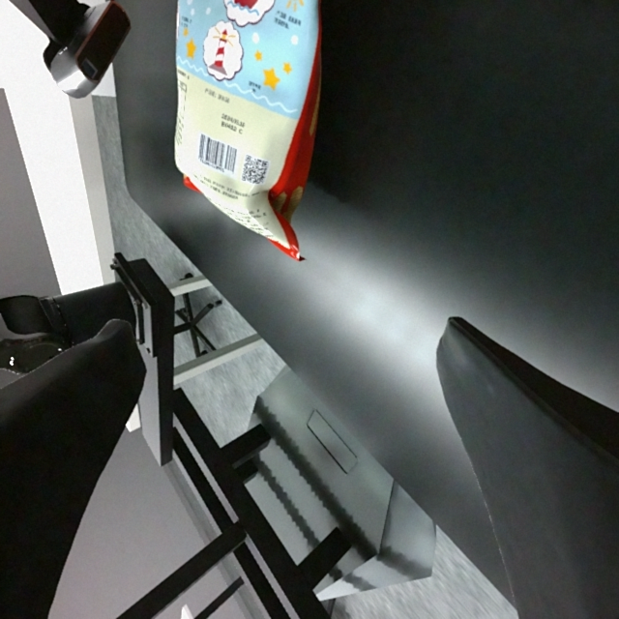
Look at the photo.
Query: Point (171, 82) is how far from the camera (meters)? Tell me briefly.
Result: Around 0.394 m.
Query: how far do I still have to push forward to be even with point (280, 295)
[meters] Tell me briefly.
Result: 0.230 m in the pointing direction.
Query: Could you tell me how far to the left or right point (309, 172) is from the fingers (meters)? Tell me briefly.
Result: Probably 0.006 m right.
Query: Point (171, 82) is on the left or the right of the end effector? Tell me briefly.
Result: Pretty sure it's left.
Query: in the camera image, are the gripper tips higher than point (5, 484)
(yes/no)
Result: Yes.
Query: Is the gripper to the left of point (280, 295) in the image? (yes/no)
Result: no
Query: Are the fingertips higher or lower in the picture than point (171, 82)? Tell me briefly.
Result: In the picture, the fingertips appear lower than point (171, 82).
